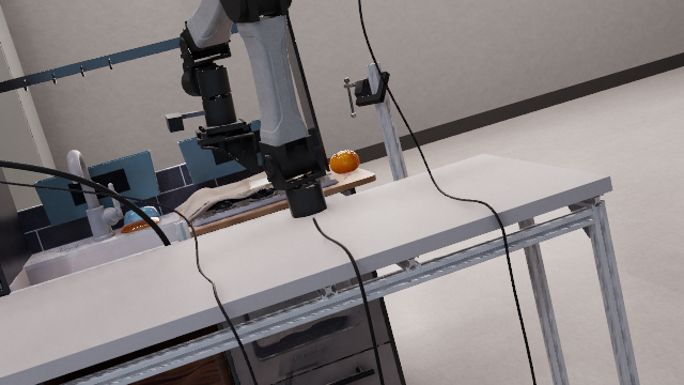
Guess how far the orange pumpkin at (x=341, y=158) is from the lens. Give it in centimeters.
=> 158
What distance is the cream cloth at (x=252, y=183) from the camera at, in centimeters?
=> 153
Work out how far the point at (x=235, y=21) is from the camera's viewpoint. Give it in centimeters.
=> 114
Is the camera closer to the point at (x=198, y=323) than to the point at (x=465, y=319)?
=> yes
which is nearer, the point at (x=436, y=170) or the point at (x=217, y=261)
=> point at (x=217, y=261)
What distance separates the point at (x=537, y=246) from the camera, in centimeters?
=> 119
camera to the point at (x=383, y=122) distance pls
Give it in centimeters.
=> 130
